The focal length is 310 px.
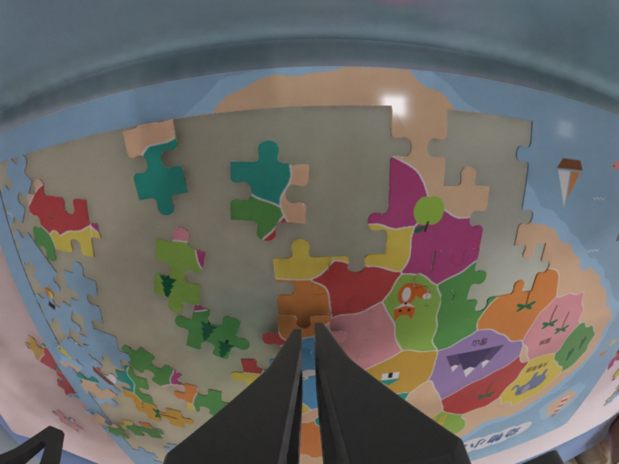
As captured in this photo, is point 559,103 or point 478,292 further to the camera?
point 478,292

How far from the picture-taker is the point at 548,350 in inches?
5.68

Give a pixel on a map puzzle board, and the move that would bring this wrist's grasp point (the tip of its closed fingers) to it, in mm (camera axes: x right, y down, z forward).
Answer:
(399, 139), offset (31, -72, -13)

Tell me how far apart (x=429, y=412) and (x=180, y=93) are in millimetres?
212

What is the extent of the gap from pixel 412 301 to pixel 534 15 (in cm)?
12.5

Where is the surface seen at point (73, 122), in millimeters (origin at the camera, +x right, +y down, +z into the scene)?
(-93, -44, 90)

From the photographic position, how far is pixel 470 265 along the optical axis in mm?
117

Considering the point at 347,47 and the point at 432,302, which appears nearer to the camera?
the point at 347,47

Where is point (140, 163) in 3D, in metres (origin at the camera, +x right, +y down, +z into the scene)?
(-0.062, -0.025, 0.099)

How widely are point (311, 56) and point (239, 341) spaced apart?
4.67 inches

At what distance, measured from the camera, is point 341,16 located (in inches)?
2.93

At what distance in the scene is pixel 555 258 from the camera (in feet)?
0.39

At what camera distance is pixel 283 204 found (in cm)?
10.5

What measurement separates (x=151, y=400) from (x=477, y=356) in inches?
7.61

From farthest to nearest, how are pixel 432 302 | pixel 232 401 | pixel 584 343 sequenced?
pixel 584 343, pixel 432 302, pixel 232 401

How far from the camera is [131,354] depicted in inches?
5.30

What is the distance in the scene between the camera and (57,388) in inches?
6.40

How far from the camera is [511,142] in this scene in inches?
3.84
